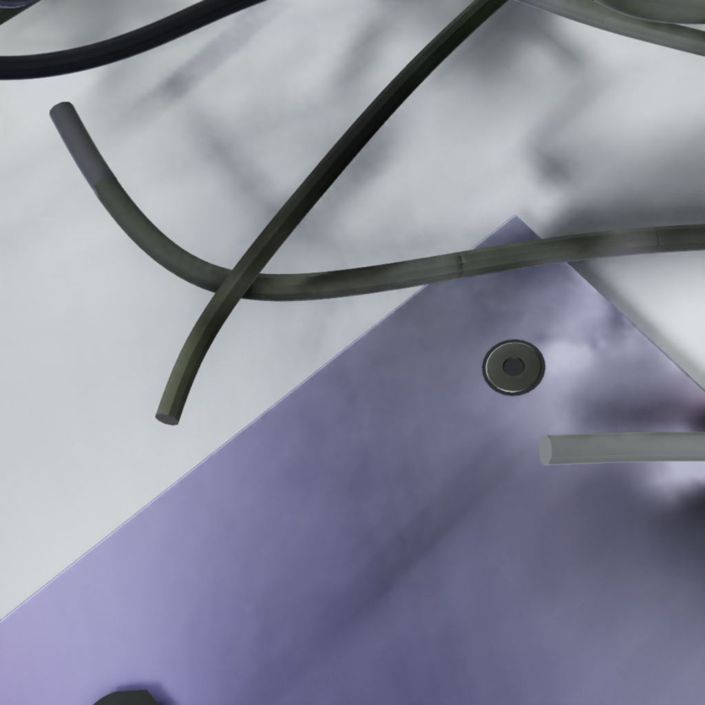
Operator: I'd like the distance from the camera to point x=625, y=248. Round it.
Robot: That's 37 centimetres.
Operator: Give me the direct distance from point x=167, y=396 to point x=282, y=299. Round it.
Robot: 4 centimetres
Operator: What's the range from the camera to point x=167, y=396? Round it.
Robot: Roughly 34 centimetres from the viewpoint.
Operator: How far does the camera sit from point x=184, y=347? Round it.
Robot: It's 35 centimetres away.
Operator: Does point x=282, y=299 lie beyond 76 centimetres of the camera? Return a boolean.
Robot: false
